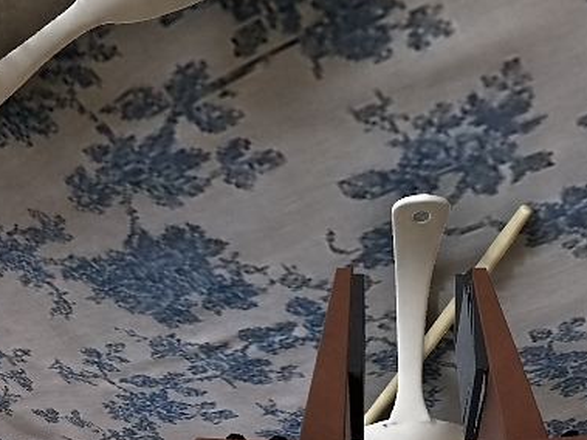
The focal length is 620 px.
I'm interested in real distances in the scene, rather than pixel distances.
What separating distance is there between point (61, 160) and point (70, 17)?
6.5 centimetres

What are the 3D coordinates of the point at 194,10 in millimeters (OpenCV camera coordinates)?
(-26, -52, 148)

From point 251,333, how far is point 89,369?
9.4 centimetres

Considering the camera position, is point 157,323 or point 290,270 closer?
point 290,270

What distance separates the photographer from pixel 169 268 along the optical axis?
218 mm

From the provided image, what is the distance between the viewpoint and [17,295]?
0.244 meters

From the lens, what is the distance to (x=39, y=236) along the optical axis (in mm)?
216

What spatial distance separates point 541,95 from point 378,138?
0.046m

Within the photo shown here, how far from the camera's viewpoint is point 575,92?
148 millimetres

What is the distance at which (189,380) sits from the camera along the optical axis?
0.889 feet

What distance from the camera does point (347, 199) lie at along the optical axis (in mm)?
184

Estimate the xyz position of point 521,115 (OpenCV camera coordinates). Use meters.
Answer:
(0.061, -0.028, 0.156)

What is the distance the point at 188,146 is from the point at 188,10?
0.140ft

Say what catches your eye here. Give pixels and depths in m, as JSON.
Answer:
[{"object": "light chopstick", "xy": [513, 231], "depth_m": 0.177}, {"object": "white spoon", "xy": [398, 439], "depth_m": 0.237}]

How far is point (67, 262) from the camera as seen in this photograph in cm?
22.4

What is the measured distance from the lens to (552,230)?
0.182m

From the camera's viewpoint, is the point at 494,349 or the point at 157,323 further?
the point at 157,323

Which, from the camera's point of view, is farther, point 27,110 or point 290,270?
point 290,270
